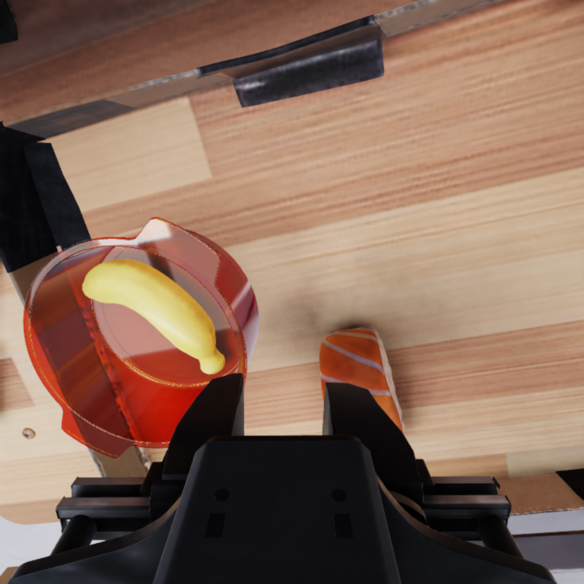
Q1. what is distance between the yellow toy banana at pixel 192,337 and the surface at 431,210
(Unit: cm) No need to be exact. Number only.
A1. 11

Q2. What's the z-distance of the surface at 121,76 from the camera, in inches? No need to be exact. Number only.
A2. 7

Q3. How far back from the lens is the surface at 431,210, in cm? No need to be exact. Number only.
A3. 17

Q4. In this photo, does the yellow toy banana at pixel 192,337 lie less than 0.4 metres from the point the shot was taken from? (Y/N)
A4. Y

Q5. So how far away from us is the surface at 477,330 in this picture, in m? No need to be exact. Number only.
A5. 0.18

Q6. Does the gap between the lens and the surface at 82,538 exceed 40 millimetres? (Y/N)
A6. Y

